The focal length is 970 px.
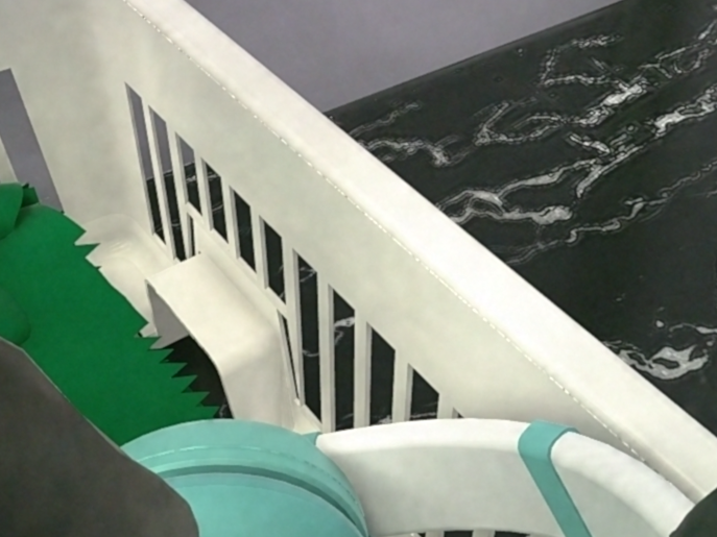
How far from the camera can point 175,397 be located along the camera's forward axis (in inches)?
12.32

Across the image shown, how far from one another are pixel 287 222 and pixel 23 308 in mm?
100

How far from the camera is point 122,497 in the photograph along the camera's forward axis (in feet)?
0.20

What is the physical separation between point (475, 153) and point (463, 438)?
323 millimetres

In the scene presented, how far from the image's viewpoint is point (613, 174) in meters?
0.50

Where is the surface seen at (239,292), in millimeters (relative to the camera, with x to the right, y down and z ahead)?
(-44, 9, 363)

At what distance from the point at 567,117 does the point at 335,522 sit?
383 mm

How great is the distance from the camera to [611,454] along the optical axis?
0.604 feet

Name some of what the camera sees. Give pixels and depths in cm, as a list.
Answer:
- white plastic basket (302, 163): 27.9 cm

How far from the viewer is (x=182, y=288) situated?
1.201 feet

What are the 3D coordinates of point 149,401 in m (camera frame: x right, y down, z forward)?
(-0.066, 0.042, 0.309)

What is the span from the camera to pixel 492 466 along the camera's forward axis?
0.692ft

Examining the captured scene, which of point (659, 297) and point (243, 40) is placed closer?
point (659, 297)

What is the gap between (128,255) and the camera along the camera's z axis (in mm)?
450

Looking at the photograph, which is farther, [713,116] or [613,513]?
[713,116]

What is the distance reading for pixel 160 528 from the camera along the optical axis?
69 millimetres

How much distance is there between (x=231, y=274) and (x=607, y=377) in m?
0.19

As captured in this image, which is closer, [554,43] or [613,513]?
[613,513]
